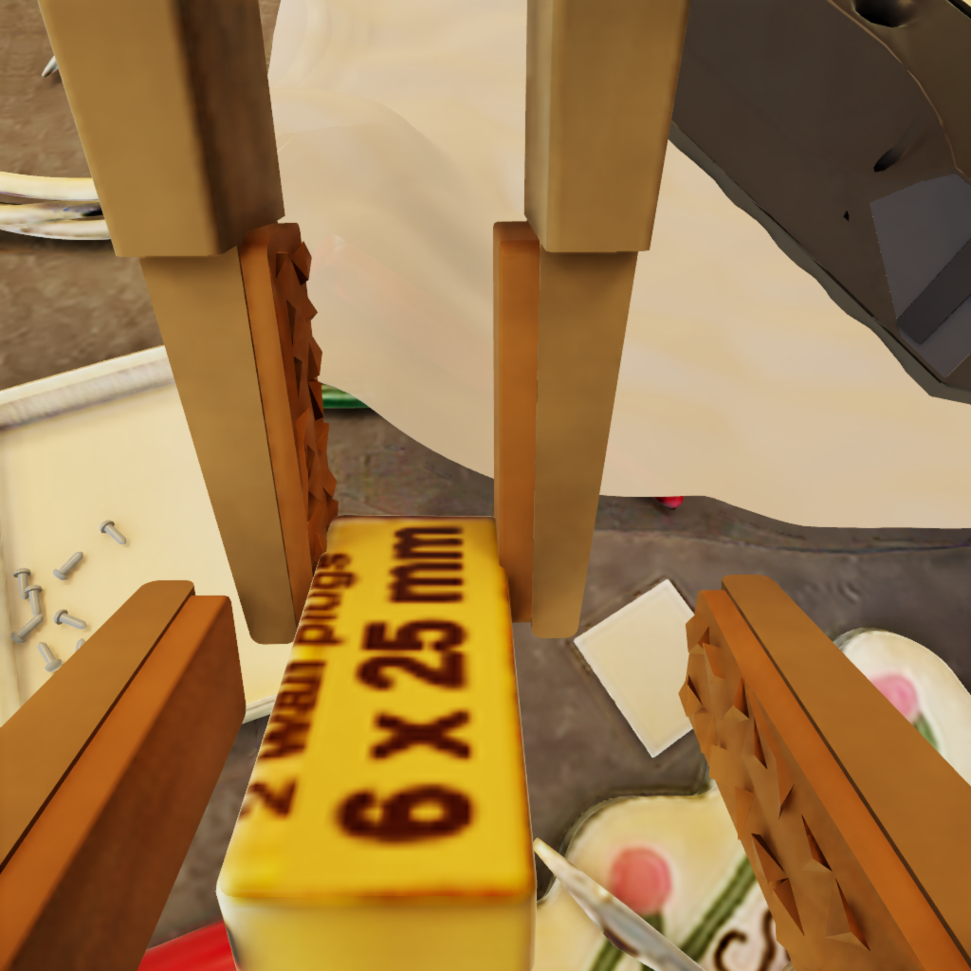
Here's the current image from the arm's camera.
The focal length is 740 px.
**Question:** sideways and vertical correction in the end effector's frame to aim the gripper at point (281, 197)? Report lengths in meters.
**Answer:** left 0.016 m; up 0.036 m

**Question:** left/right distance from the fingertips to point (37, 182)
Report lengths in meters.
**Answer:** left 0.137 m

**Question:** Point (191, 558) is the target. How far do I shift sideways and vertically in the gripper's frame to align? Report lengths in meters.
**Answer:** left 0.079 m; down 0.061 m

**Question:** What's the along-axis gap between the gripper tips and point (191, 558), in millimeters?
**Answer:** about 137 mm

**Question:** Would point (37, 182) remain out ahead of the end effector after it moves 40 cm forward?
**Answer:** no

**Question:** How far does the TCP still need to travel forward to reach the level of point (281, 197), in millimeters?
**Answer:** about 17 mm

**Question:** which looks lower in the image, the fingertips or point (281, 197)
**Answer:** the fingertips

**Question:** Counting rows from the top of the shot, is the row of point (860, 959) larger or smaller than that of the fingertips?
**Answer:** larger

